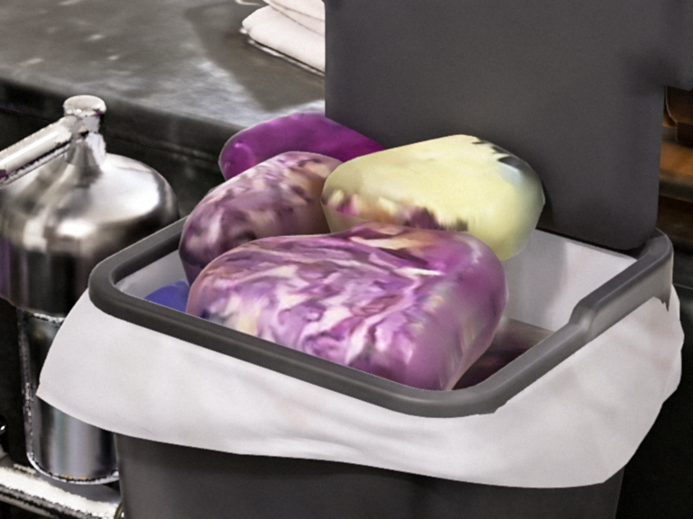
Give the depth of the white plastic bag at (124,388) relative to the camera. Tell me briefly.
The white plastic bag at (124,388) lies at roughly 39.3 inches from the camera.
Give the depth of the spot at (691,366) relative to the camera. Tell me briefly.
The spot at (691,366) lies at roughly 43.4 inches from the camera.
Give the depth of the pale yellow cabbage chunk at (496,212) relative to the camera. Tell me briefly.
The pale yellow cabbage chunk at (496,212) lies at roughly 40.9 inches from the camera.
